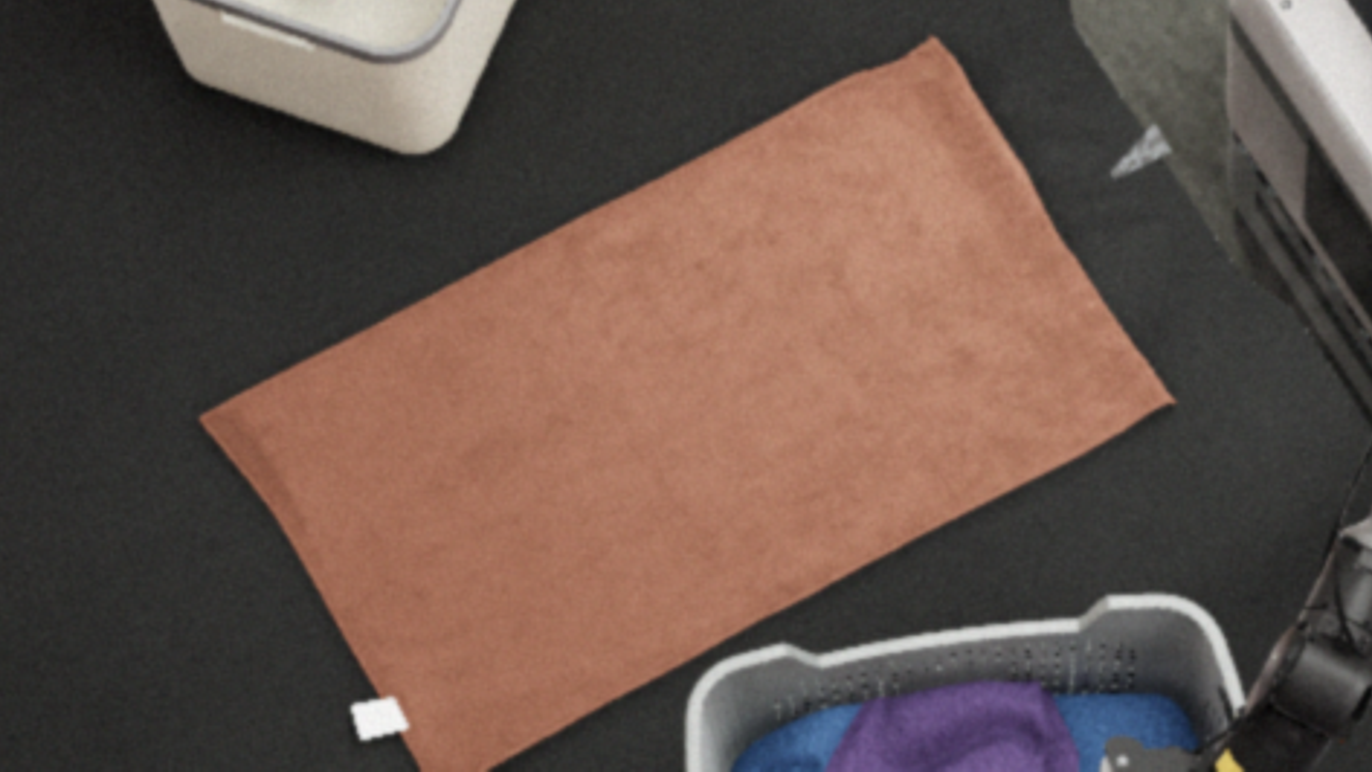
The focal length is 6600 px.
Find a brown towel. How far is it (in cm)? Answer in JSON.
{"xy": [778, 407], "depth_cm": 470.5}
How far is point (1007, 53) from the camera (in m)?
4.814
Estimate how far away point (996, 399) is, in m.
4.699
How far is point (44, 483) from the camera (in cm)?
471.3
